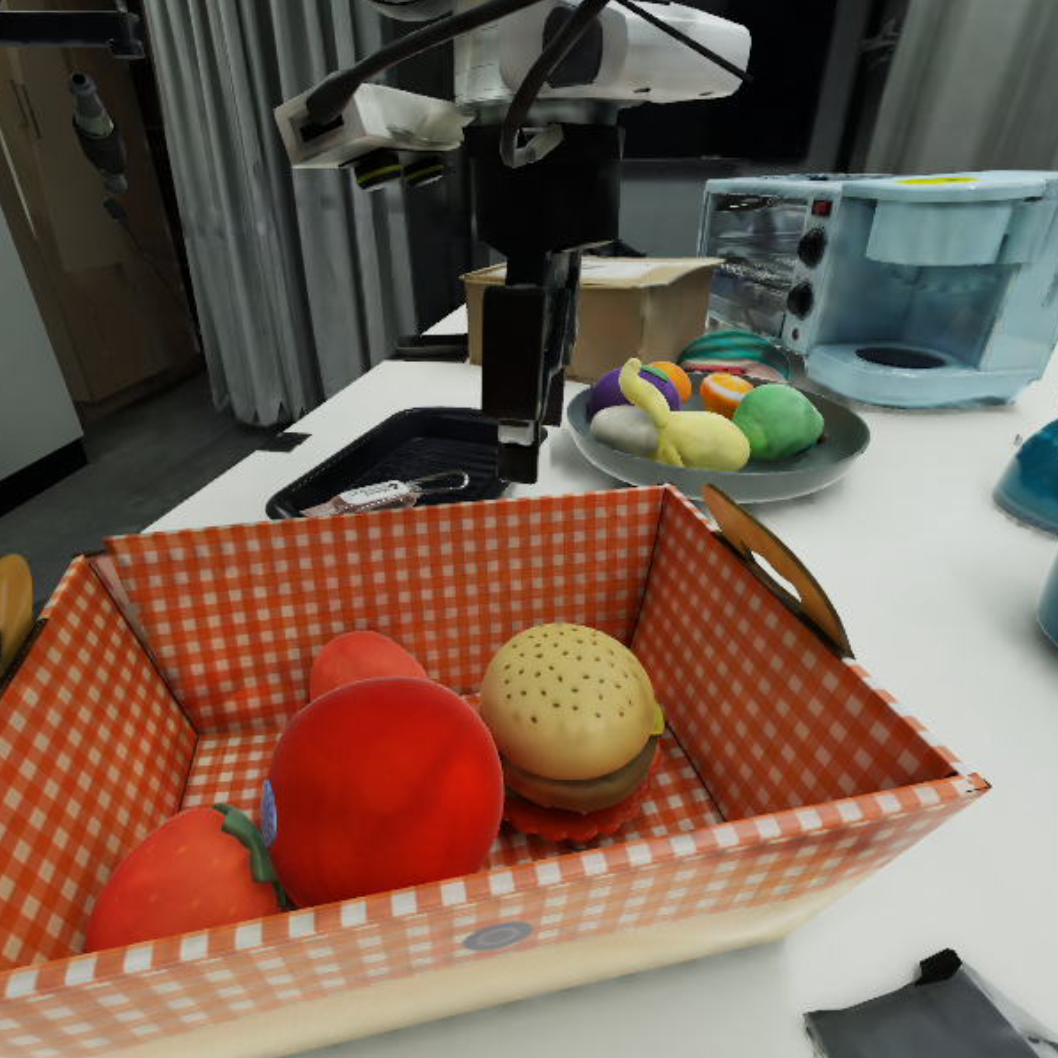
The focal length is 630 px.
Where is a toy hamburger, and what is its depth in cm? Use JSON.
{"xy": [566, 711], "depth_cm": 21.5}
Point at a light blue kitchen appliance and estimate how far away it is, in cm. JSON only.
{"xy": [987, 318], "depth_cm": 61.8}
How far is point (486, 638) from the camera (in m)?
0.304
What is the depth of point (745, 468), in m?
0.529
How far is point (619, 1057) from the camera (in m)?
0.189
